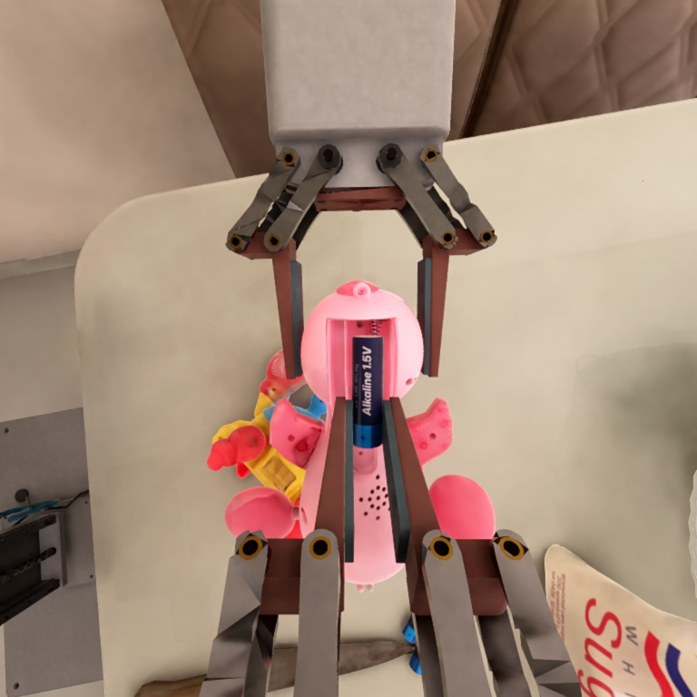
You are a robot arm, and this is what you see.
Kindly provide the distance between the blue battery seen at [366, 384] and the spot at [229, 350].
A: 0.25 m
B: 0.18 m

A

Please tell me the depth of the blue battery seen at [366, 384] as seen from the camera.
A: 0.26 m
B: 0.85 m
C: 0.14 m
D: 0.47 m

C

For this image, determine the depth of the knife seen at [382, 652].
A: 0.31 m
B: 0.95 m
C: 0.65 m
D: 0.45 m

A

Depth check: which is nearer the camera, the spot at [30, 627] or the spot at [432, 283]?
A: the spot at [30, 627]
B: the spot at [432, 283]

B

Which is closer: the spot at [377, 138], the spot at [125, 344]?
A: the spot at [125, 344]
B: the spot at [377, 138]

B

